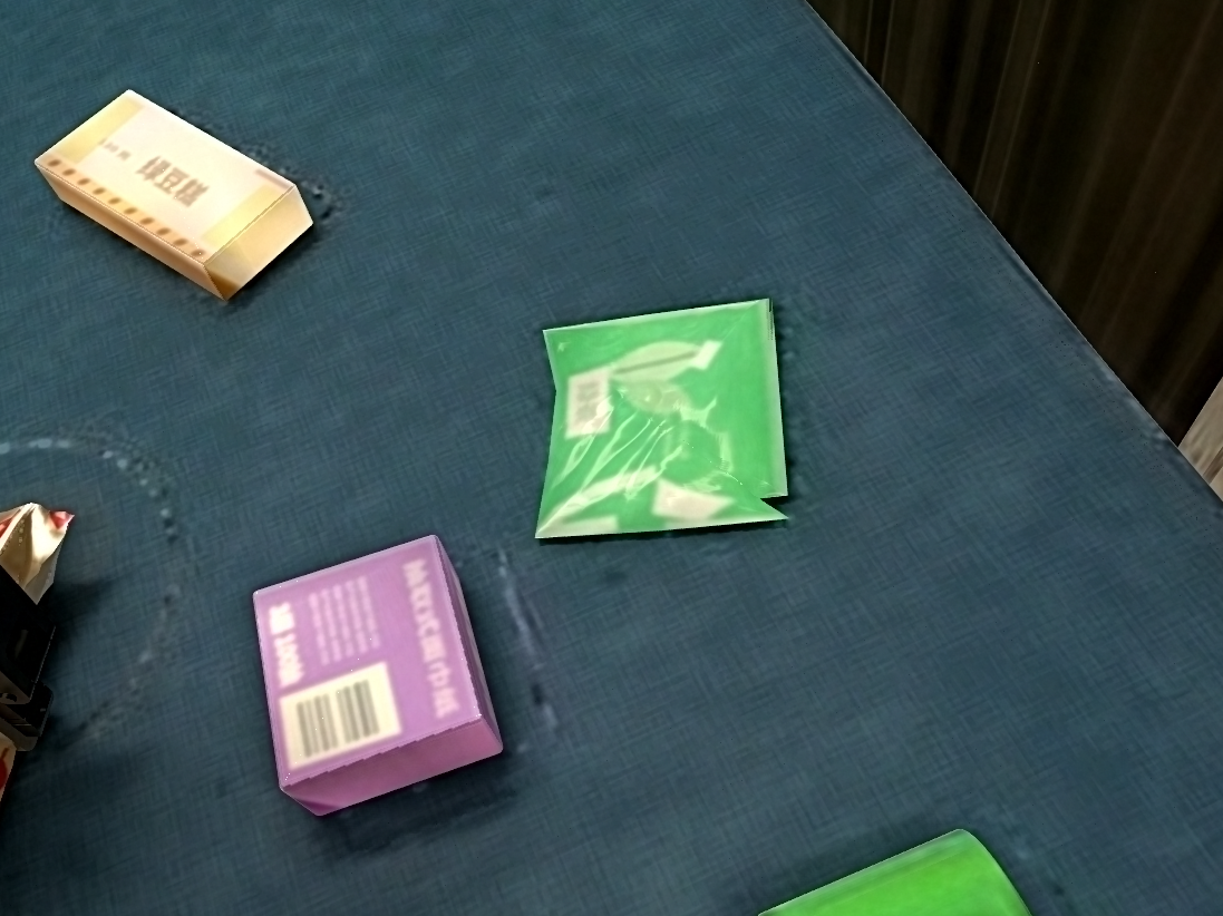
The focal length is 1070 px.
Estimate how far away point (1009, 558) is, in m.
0.366
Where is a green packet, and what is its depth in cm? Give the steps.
Position in the image: (669, 450)
Endpoints: (551, 427), (780, 409)
Size in pixels = √((780 - 551)² + (427 - 409)²) = 230 px
Real size ≈ 8.6 cm
Depth = focal length × real size / size in pixels = 1070 × 8.6 / 230 = 40.0 cm
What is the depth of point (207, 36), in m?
0.552
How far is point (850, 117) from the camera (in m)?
0.476
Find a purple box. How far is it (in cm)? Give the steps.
Position in the image: (384, 689)
Endpoints: (332, 566), (402, 786)
Size in pixels = √((402 - 332)² + (786 - 566)²) = 231 px
Real size ≈ 7.5 cm
Depth = focal length × real size / size in pixels = 1070 × 7.5 / 231 = 34.7 cm
